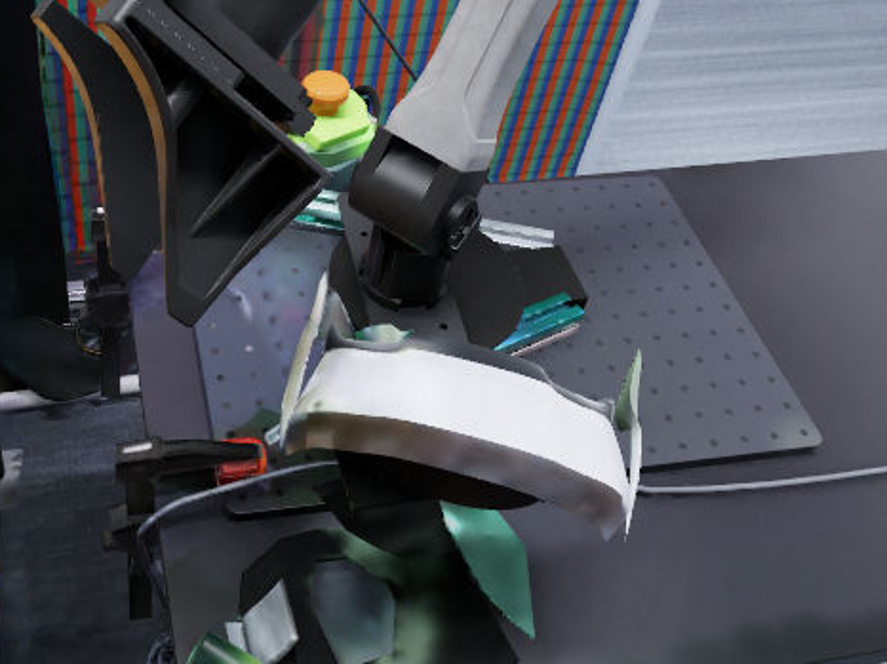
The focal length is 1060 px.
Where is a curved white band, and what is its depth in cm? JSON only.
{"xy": [444, 396], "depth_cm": 52.3}
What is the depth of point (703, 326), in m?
0.867
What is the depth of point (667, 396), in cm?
81.2
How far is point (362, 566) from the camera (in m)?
0.697
